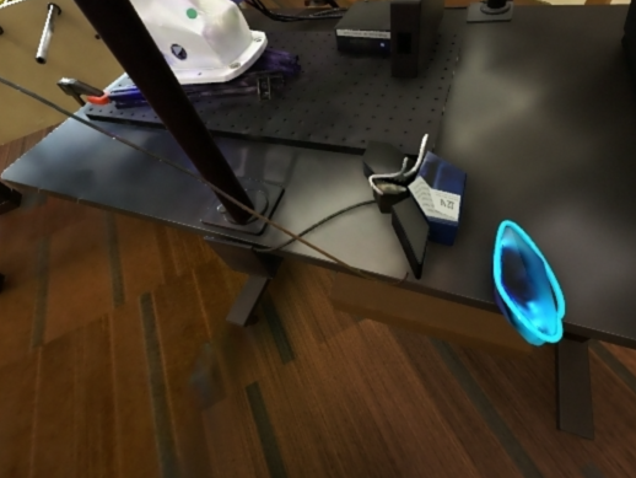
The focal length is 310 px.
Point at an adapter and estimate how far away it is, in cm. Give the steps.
Position in the image: (432, 189)
Edge pixels: (410, 194), (462, 202)
Span in the image = sqrt((462 - 410)^2 + (202 - 194)^2) = 53 px
Physical span ≈ 5.0 cm
Distance = focal length * physical span / span in the image = 310 * 5.0 / 53 = 29.2 cm
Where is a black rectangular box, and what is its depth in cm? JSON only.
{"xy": [408, 38], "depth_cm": 42.3}
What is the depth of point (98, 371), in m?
1.108
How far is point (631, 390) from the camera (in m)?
0.851
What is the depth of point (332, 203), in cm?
36.9
